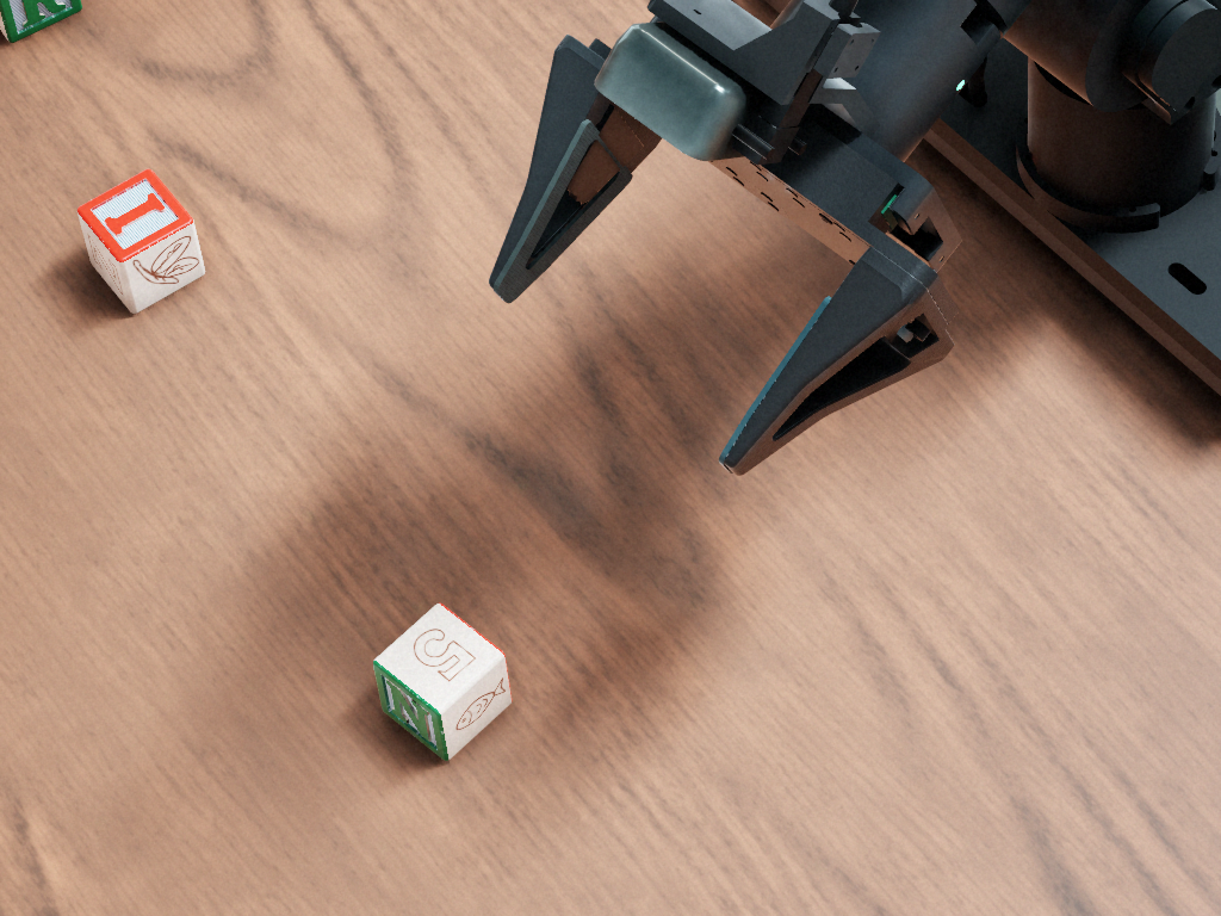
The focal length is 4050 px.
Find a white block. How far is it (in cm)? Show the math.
Location: (440, 658)
Edges: (401, 635), (485, 727)
Size in the image = sqrt((485 - 401)^2 + (727 - 635)^2) = 125 px
Actual size ≈ 4.1 cm
Distance = focal length * actual size / size in the image = 4050 * 4.1 / 125 = 132.8 cm
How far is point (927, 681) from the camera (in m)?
1.298
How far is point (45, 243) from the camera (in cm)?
142.6
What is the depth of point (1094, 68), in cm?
125.7
